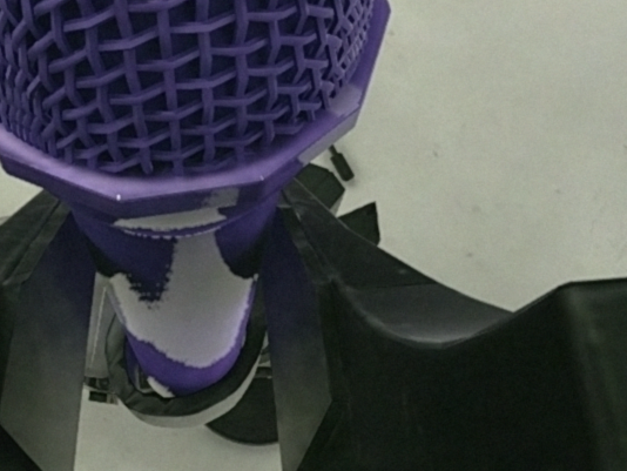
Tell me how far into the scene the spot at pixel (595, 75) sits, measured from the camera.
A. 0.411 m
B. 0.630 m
B
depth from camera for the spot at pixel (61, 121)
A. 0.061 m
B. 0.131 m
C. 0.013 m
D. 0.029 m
A
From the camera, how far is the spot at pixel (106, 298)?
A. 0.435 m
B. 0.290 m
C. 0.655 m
B
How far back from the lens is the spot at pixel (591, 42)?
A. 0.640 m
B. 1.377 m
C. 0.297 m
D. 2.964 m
A
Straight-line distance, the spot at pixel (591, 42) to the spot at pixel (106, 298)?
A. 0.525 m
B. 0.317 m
A
